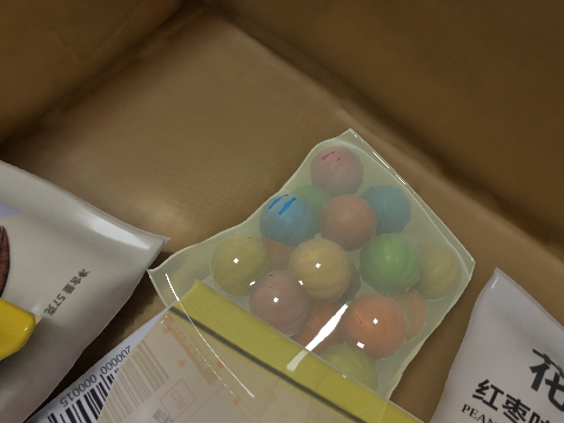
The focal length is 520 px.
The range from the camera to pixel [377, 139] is 205 mm.
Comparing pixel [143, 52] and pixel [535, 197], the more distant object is pixel [143, 52].
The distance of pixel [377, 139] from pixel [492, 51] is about 57 mm.
